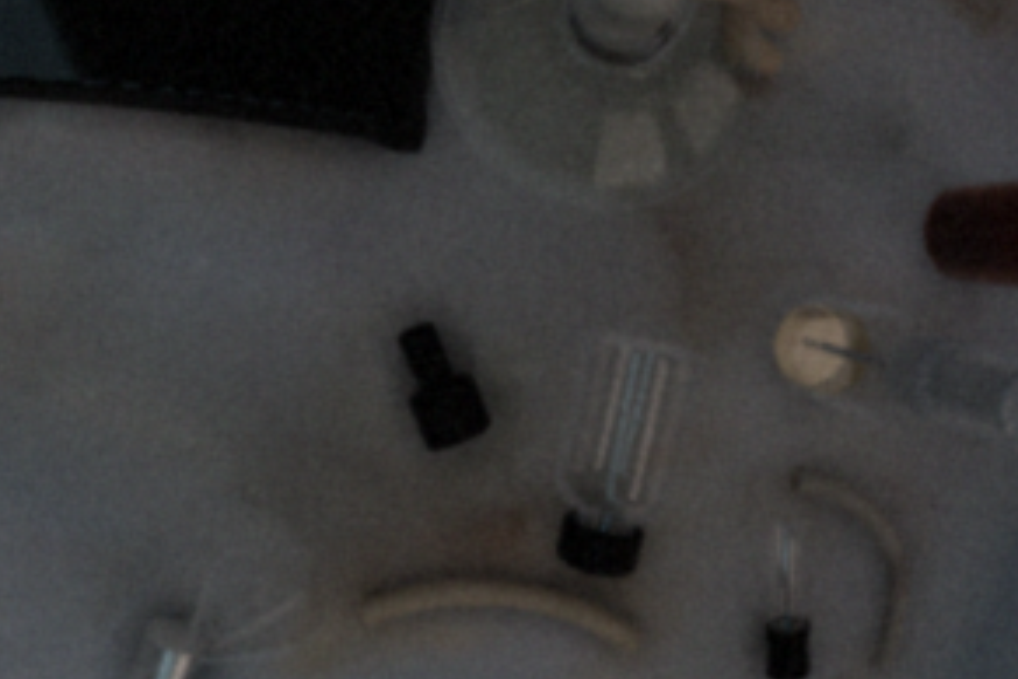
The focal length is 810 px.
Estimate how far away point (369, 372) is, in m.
0.23
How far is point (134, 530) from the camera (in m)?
0.24
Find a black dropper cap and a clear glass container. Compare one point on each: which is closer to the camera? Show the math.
Black dropper cap: at (449, 414), depth ≈ 20.9 cm
Clear glass container: at (694, 89), depth ≈ 15.5 cm
Depths: 15.5 < 20.9
Answer: clear glass container
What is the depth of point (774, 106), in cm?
20.7
